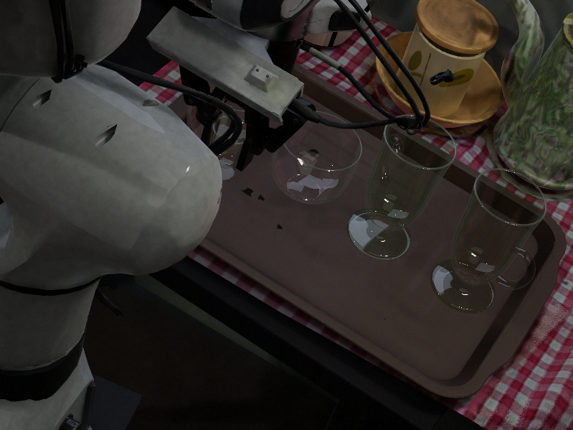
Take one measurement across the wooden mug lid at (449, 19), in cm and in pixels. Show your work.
Physical span ≈ 9.7 cm
Opposite edges: (416, 6), (497, 39)
Span in pixels = √((497 - 416)² + (39 - 6)²) = 87 px
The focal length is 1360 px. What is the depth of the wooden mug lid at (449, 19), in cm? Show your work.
Depth = focal length × physical span / span in pixels = 1360 × 9.7 / 87 = 151.6 cm
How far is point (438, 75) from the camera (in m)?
1.043
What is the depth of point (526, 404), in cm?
130.6
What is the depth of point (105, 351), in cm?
208.6
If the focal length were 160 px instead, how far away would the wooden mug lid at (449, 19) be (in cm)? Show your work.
Depth = focal length × physical span / span in pixels = 160 × 9.7 / 87 = 17.8 cm
